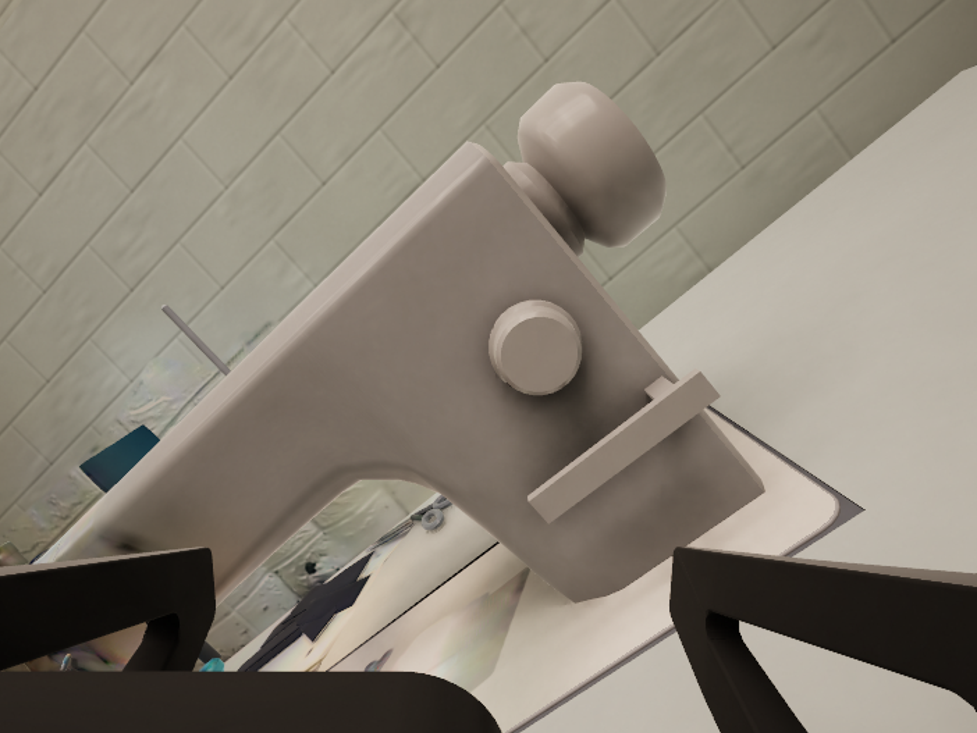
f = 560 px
the point at (95, 529) lateral offset from jaws - 0.19 metres to the left
the point at (393, 392) relative offset (hand frame) - 0.02 metres to the left, then 0.01 metres up, then 0.17 metres forward
the point at (388, 292) up/down from approach axis (gripper frame) - 0.06 metres up
depth to the point at (388, 292) - 0.26 metres
forward fingertip travel left to the point at (95, 529) - 0.19 metres
